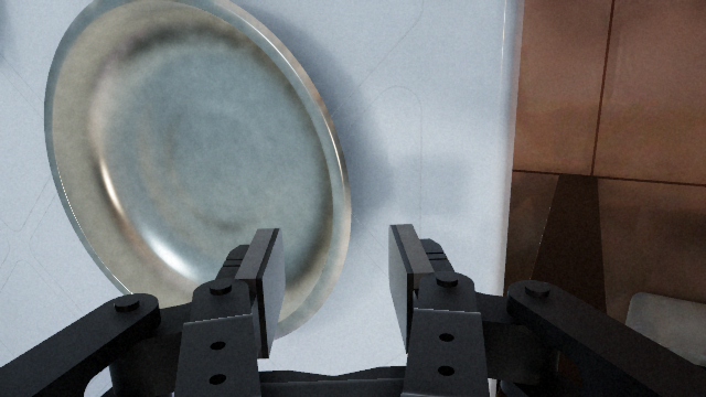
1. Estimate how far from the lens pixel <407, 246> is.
13.8cm.
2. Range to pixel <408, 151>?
21.6cm.
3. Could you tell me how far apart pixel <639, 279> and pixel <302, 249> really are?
86.7cm.
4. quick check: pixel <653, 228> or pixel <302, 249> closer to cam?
Pixel <302, 249>.
